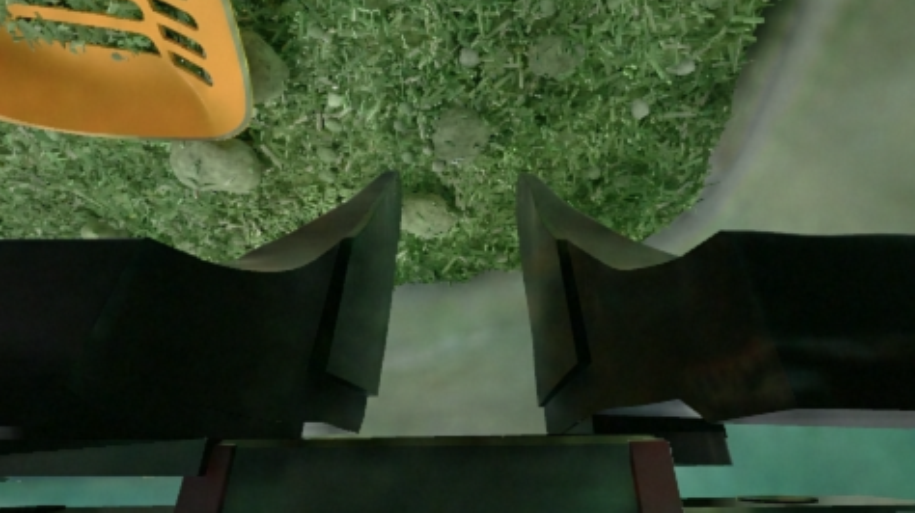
What's the horizontal offset of the yellow-orange litter scoop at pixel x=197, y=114 from the tool tip in this view?
Answer: Left 0.083 meters
Tell me whether the spot at pixel x=213, y=176 sits left of the fingers. Answer yes or no.
Answer: Yes
Is the spot at pixel x=441, y=26 within a radius of 0.03 meters around the gripper fingertips? Answer yes or no.
Answer: No
By how much should the gripper move forward to bring its tips level with the yellow-orange litter scoop?
Answer: 0.012 meters
What's the remaining forward stroke to the spot at pixel x=213, y=176?
Answer: 0.009 meters
